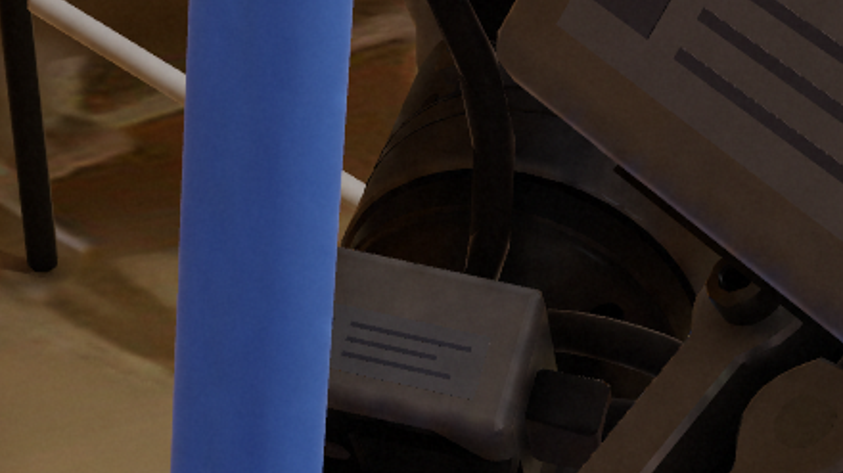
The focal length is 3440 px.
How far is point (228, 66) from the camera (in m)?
0.438
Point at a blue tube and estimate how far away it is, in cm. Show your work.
Position in the image: (296, 16)
Opposite edges: (180, 222), (336, 233)
Size in the image = sqrt((336 - 180)^2 + (233 - 222)^2) = 156 px
Physical size: about 2.1 cm
Depth = focal length * physical size / size in the image = 3440 * 2.1 / 156 = 46.3 cm
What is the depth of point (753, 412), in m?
0.250
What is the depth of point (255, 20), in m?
0.434
